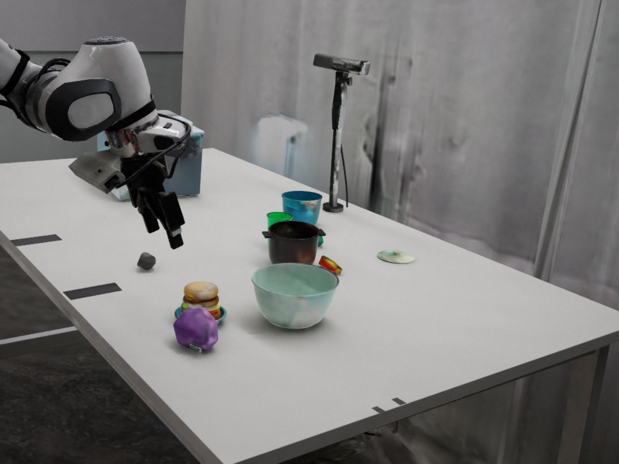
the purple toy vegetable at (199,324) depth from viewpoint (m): 1.26
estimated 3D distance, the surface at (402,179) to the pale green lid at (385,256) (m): 0.51
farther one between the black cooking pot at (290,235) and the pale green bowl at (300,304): black cooking pot
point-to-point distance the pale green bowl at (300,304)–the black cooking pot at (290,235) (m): 0.44
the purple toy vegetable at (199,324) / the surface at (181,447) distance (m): 1.24
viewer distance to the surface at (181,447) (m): 2.37
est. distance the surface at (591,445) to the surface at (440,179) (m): 0.79
